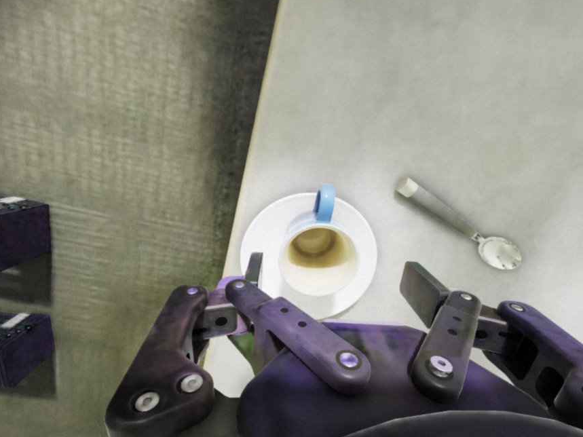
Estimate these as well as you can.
| approach-axis distance from fingertips to the spoon near (x=497, y=252) | 4.0 inches. |
| approach-axis distance from fingertips to the mug near (x=326, y=255) | 3.1 inches. |
| approach-axis distance from fingertips to point (x=484, y=141) | 4.2 inches. |
| approach-axis distance from fingertips to point (x=263, y=225) | 3.6 inches. |
